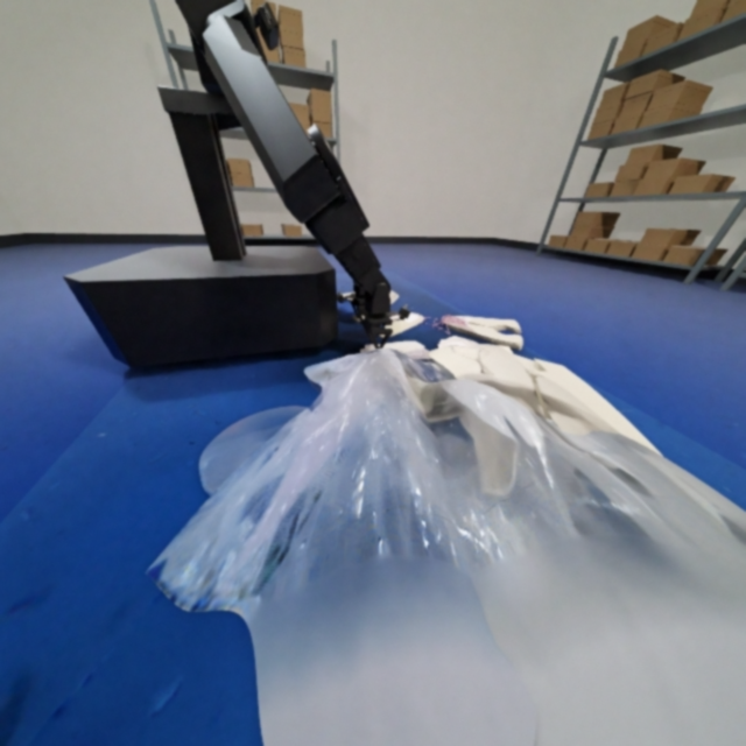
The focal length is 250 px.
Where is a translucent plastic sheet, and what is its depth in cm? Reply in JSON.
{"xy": [290, 554], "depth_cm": 27.5}
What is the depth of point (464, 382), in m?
0.54
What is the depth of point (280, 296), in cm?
64.1
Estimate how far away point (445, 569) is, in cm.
27.2
